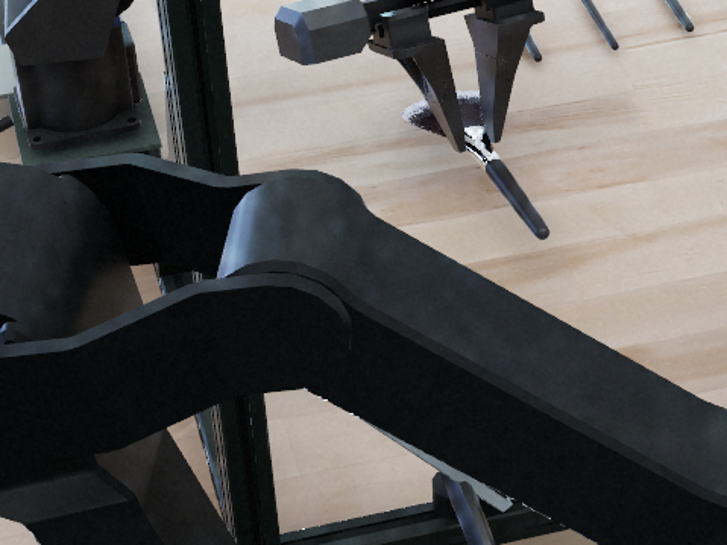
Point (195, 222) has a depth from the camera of 60.1cm.
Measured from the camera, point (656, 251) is 120.1cm away.
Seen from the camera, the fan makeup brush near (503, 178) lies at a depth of 120.6cm.
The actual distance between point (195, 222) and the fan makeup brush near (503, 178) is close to 61.8cm.
